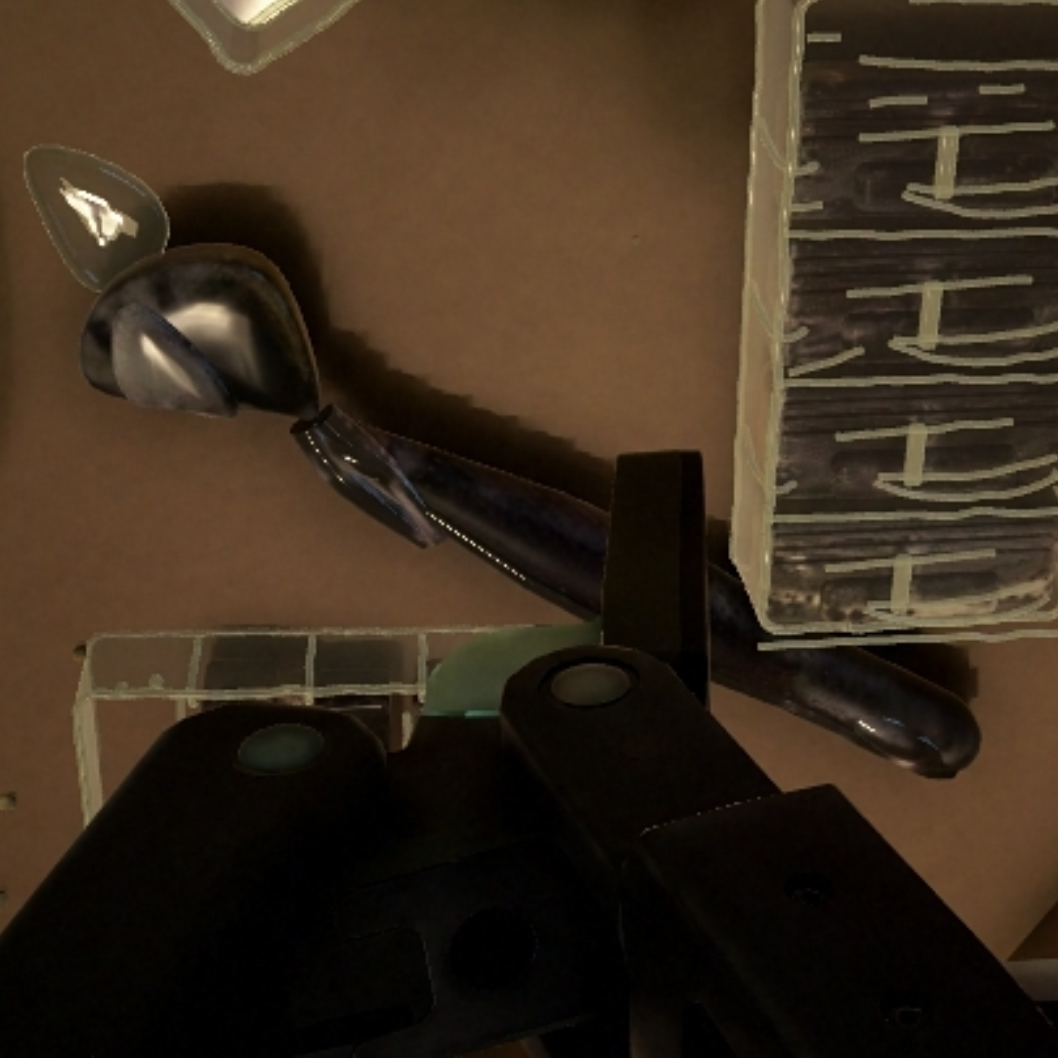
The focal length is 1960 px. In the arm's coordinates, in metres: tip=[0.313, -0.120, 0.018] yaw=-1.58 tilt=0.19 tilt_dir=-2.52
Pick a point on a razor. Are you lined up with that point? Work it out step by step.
Razor: pixel (197, 301)
Going straight down, the gripper lands at: (906, 292)
Offset right in the image ≈ -0.075 m
Offset up in the image ≈ 0.004 m
Image right, in the arm's axes = (cos(yaw), sin(yaw)) = (cos(-1.58), sin(-1.58)) = (-0.009, -1.000)
Image up, in the arm's axes = (-sin(yaw), cos(yaw)) = (1.000, -0.009)
Move = offset right * image right + offset up * image up = -0.075 * (-0.009, -1.000) + 0.004 * (1.000, -0.009) = (0.005, 0.075) m
Target = tip + move = (0.313, -0.120) + (0.005, 0.075) = (0.318, -0.045) m
Length of the move = sqrt(0.005^2 + 0.075^2) = 0.075 m
Lined up (within 0.02 m)? 0.075 >= 0.02, so no
